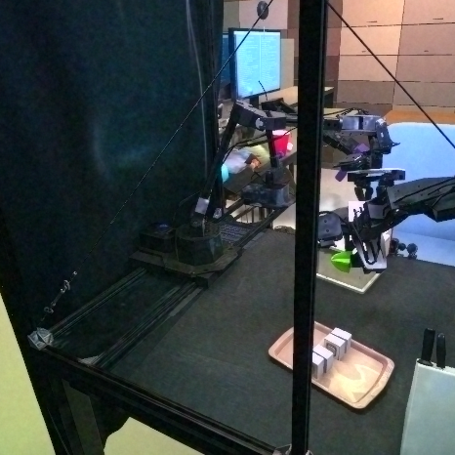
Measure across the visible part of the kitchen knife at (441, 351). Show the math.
Physical span ≈ 5.1 cm
Edges: (441, 333), (441, 368)
Span in the image = 368 - 333 = 35 px
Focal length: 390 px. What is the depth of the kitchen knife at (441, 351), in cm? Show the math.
Depth = focal length × physical span / span in the image = 390 × 5.1 / 35 = 56.8 cm
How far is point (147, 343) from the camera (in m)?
0.845
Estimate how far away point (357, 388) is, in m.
0.720
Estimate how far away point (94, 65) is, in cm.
86.4
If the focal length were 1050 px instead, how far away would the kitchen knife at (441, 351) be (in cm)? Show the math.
Depth = focal length × physical span / span in the image = 1050 × 5.1 / 35 = 153.0 cm
